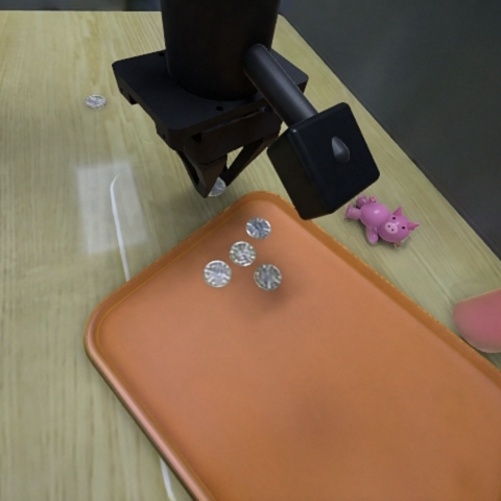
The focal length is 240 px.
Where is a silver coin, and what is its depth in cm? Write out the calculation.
Location: (213, 278)
Opposite edges: (203, 273), (231, 273)
Size in pixels = 231 − 203 = 28 px
True size ≈ 2.5 cm
Depth = focal length × true size / size in pixels = 240 × 2.5 / 28 = 21.4 cm
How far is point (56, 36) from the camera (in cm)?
36.3
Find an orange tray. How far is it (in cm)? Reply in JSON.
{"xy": [338, 412], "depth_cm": 17.9}
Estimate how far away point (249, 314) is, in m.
0.204
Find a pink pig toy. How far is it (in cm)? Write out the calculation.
Location: (395, 227)
Opposite edges: (358, 198), (402, 239)
Size in pixels = √((402 − 358)² + (239 − 198)²) = 60 px
True size ≈ 6.2 cm
Depth = focal length × true size / size in pixels = 240 × 6.2 / 60 = 24.8 cm
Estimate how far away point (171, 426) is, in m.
0.163
